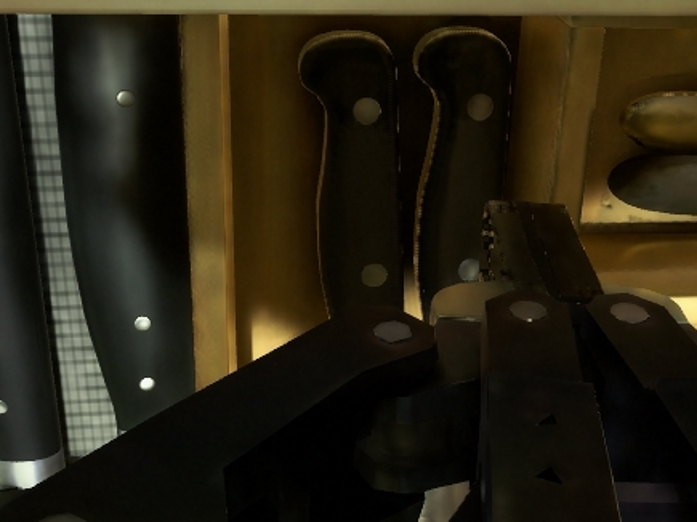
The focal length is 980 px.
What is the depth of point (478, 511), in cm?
9.7
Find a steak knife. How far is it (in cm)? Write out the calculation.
Location: (343, 90)
Edges: (319, 175), (400, 168)
Size in the image = √((400 - 319)² + (175 - 168)²) = 81 px
True size ≈ 1.8 cm
Depth = focal length × true size / size in the image = 980 × 1.8 / 81 = 21.8 cm
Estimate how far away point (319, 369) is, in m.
0.11
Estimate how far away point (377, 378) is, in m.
0.11
